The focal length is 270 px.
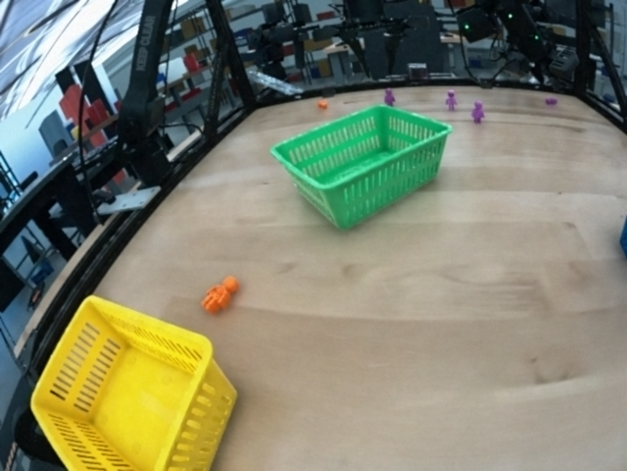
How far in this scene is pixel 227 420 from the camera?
136mm

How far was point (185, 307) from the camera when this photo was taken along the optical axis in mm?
218

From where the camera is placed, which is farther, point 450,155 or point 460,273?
point 450,155

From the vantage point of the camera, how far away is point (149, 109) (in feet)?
1.041

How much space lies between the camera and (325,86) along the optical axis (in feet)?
1.931

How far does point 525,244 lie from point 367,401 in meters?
0.172

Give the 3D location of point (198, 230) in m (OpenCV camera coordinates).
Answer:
(-0.136, -0.006, 0.303)

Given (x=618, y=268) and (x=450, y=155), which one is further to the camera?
(x=450, y=155)

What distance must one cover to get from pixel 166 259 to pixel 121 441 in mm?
199

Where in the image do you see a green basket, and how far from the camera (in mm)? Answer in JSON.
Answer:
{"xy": [389, 168], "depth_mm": 214}

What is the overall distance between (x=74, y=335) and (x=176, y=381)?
97 millimetres

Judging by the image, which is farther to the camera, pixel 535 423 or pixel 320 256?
pixel 320 256

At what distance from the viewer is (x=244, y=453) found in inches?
4.78

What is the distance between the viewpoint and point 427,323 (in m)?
0.159

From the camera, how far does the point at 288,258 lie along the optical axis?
233 mm

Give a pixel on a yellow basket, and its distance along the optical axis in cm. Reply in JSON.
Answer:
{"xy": [142, 425], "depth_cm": 13.7}

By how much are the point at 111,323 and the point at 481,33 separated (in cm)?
63.6

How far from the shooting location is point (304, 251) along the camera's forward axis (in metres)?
0.234

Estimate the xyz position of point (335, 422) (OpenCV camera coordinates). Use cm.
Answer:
(1.2, 10.5, 12.8)
